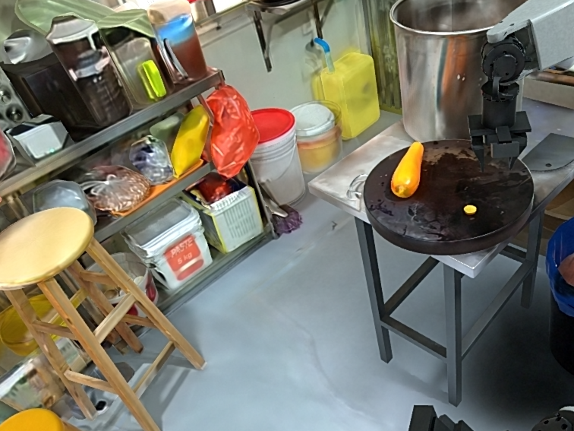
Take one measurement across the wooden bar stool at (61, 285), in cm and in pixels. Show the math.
True span ≈ 60.0 cm
Edge pixels: (12, 224), (145, 389)
Apparent span = √((145 - 12)² + (389 - 224)²) = 212 px
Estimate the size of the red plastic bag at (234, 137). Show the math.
True span ≈ 30.0 cm
Edge pixels: (229, 85), (238, 172)
Apparent span = √((238 - 229)² + (172 - 85)²) = 87 px
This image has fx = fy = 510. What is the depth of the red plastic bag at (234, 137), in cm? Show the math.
Depth = focal length · true span / apparent span = 510 · 30.0 / 87 = 175.9 cm
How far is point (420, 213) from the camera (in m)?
1.027
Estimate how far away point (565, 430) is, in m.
0.484
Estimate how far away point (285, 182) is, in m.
2.301
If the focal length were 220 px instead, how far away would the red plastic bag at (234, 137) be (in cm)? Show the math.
Depth = focal length · true span / apparent span = 220 · 30.0 / 87 = 75.9 cm
